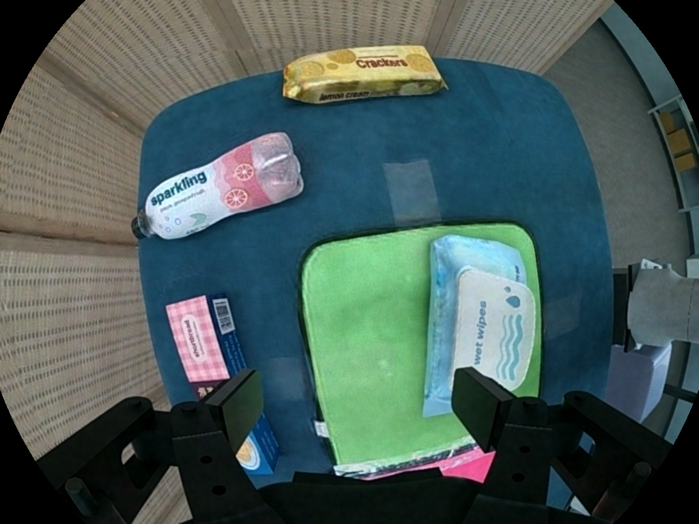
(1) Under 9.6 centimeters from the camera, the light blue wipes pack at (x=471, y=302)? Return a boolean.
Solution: false
